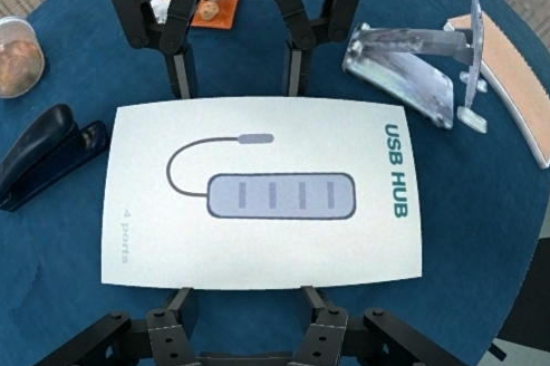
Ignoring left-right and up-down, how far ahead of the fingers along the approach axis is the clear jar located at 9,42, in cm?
1.0 centimetres
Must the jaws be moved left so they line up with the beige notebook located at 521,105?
No
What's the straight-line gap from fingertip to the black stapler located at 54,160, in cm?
18.4 centimetres
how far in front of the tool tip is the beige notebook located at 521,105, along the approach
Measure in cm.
4.7 centimetres
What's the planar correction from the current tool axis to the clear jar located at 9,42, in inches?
Left 8.5 inches, up 8.0 inches
